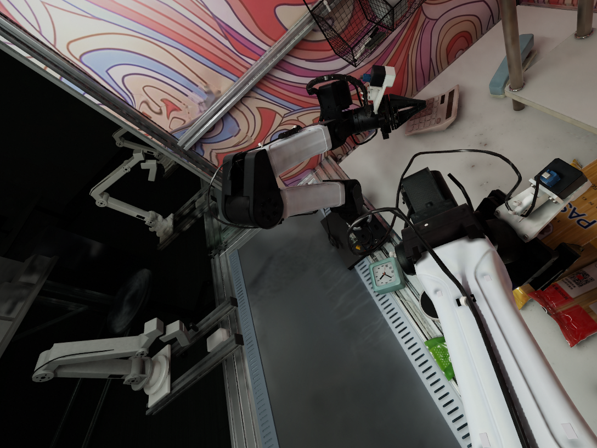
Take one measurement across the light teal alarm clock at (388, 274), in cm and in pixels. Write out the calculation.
True span ≈ 7.2 cm
Opposite edges: (370, 280), (402, 271)
Apparent span = sqrt((402 - 370)^2 + (280 - 271)^2) = 33 px
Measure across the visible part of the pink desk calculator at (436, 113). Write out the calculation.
True span ≈ 14.6 cm
Opposite edges: (406, 128), (457, 104)
Apparent span = sqrt((457 - 406)^2 + (128 - 104)^2) = 56 px
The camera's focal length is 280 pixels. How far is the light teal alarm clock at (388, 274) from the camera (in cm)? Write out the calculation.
Distance from the camera = focal length * true span / apparent span = 280 * 7.2 / 33 = 61.1 cm
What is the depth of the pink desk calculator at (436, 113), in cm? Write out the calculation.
Distance from the camera = focal length * true span / apparent span = 280 * 14.6 / 56 = 73.0 cm
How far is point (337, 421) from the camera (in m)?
0.550
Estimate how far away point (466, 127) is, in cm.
71.4
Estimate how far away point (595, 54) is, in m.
0.554
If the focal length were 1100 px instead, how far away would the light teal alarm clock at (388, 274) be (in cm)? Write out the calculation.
Distance from the camera = focal length * true span / apparent span = 1100 * 7.2 / 33 = 240.0 cm
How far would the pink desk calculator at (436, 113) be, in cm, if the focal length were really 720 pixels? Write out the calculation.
Distance from the camera = focal length * true span / apparent span = 720 * 14.6 / 56 = 187.7 cm
